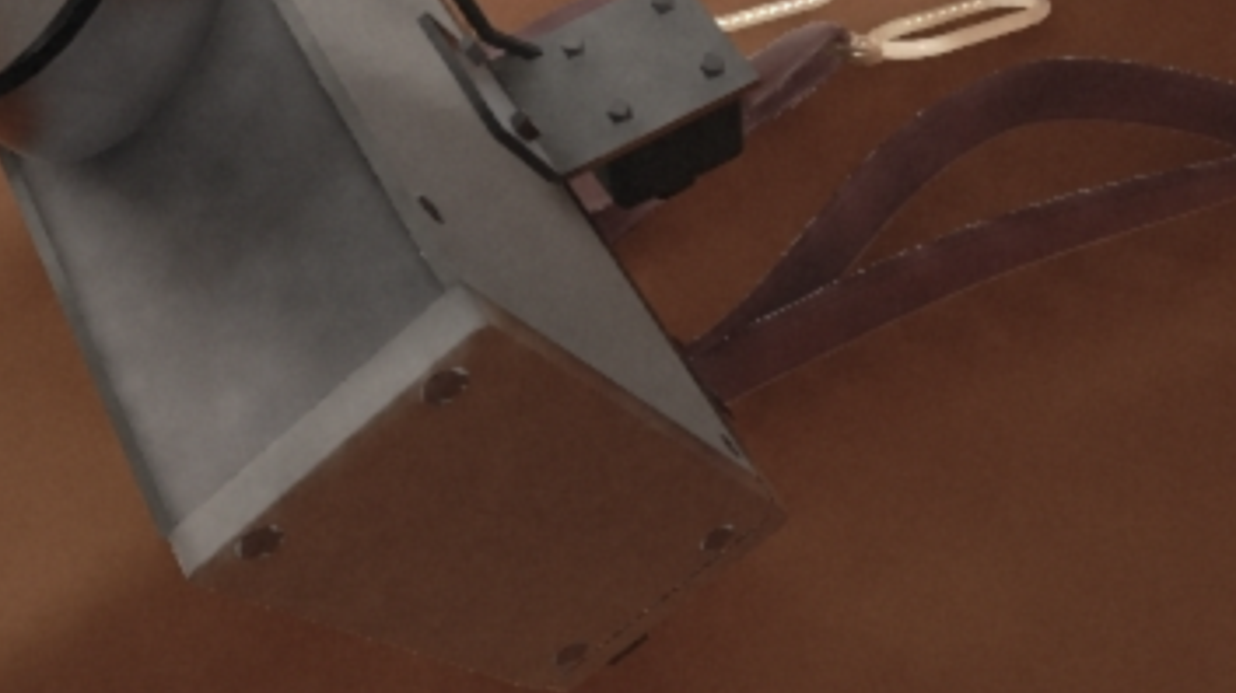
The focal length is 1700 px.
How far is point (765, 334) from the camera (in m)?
0.339
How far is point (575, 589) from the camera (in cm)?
22.4
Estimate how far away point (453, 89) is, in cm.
24.2
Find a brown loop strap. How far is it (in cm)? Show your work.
Pixel: (947, 131)
Edges: (942, 98), (1012, 272)
Apparent size = sqrt((1012 - 942)^2 + (272 - 98)^2) = 188 px
Physical size: about 3.9 cm
Depth = focal length * physical size / apparent size = 1700 * 3.9 / 188 = 35.3 cm
